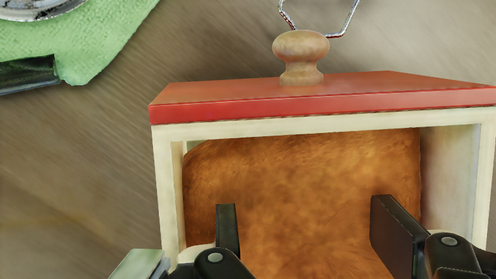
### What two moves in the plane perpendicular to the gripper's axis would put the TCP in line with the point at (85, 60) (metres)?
Go 0.096m left and 0.056m up.

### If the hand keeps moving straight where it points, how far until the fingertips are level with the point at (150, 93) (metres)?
The point at (150, 93) is 0.073m ahead.

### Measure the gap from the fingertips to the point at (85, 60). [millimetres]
131mm.

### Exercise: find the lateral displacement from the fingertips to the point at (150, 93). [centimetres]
Best guess: 6.6cm left.

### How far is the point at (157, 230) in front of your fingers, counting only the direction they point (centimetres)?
7.1cm ahead.

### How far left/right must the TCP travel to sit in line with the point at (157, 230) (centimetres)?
Probably 6.7cm left.

